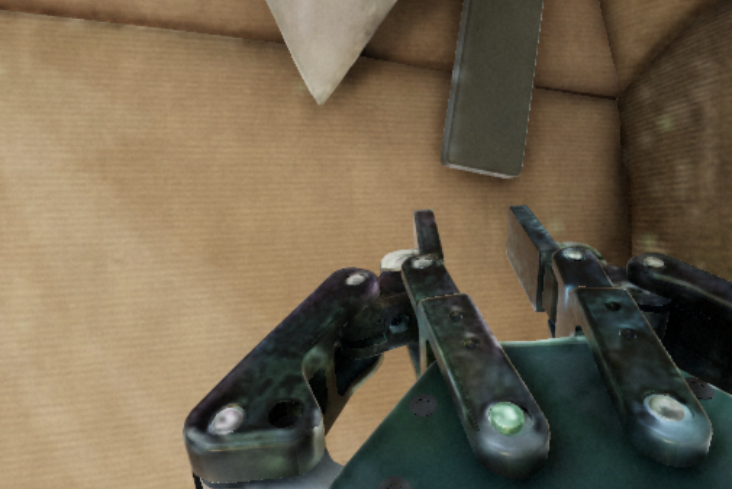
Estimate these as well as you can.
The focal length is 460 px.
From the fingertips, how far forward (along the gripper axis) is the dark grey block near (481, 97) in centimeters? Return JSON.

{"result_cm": 7.9}

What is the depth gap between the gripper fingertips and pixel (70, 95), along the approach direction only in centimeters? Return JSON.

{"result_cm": 5.6}

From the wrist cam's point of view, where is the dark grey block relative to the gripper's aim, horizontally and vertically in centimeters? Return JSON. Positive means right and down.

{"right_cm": 1.9, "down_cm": -3.8}

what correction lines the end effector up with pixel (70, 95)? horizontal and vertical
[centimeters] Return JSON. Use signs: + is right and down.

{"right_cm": -17.3, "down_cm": -4.4}

